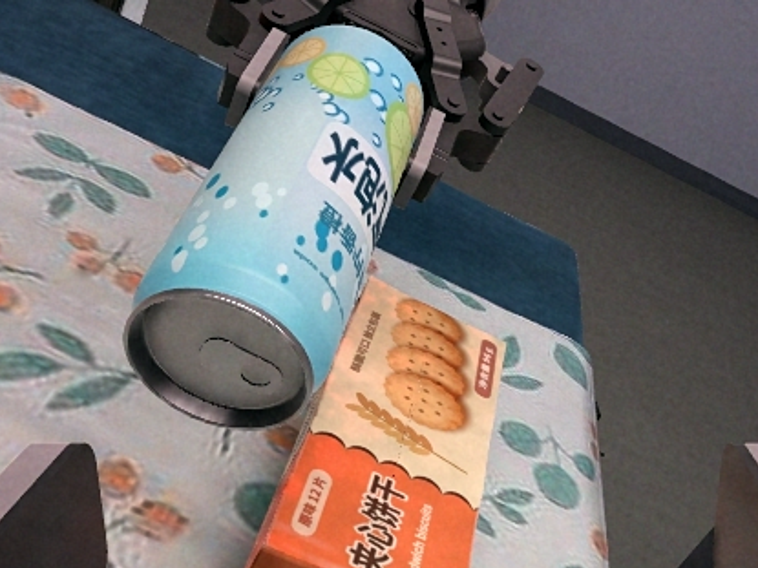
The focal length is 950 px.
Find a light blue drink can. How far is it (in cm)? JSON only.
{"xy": [218, 311], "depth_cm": 24.1}
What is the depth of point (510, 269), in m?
0.767
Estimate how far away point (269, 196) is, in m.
0.258
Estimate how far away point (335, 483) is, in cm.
39.9
